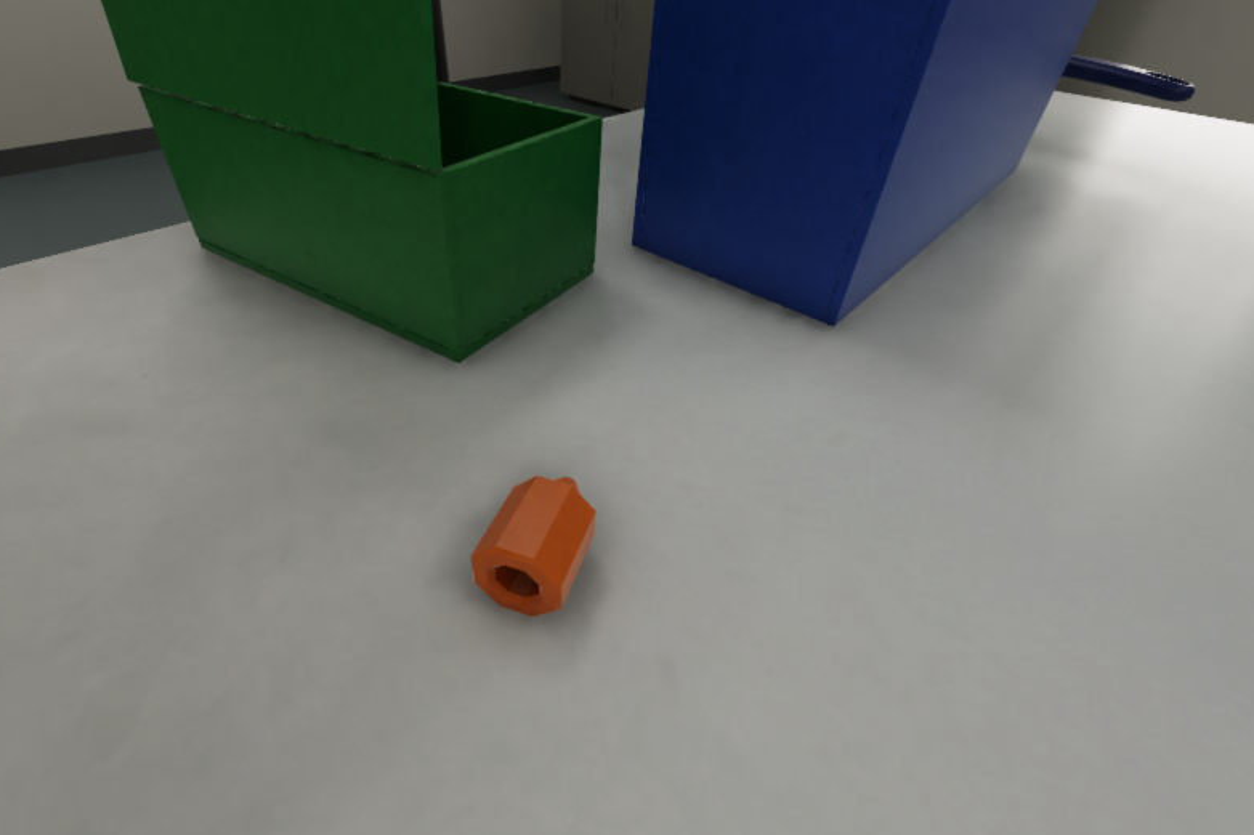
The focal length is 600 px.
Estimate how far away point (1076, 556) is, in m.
0.172
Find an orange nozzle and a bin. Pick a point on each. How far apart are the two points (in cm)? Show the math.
Orange nozzle: pixel (531, 552), depth ~ 13.4 cm
Bin: pixel (289, 135), depth ~ 20.9 cm
Gap across the image ~ 15.9 cm
Depth gap = 20.9 - 13.4 = 7.5 cm
Distance = sqrt(gap across the image**2 + depth gap**2) = sqrt(15.9**2 + 7.5**2) = 17.6 cm
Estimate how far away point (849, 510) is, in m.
0.181
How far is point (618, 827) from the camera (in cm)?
11.5
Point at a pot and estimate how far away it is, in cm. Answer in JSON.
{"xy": [1144, 87], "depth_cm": 44.6}
